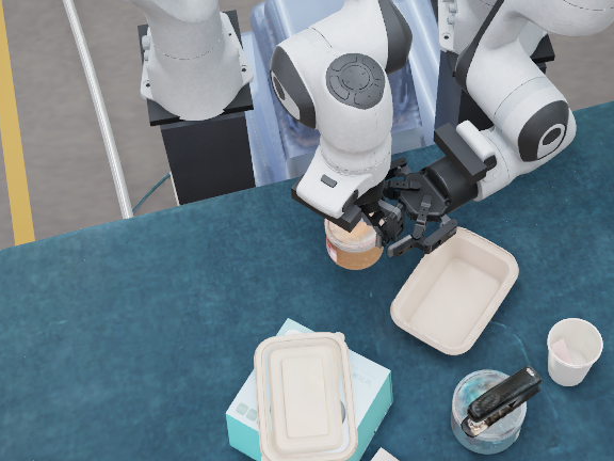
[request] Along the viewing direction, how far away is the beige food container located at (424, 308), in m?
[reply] approx. 1.79 m
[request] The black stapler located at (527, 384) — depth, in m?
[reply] approx. 1.60 m
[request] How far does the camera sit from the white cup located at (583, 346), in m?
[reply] approx. 1.71 m
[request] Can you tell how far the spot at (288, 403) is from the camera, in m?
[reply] approx. 1.61 m
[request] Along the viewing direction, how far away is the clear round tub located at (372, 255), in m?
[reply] approx. 1.68 m
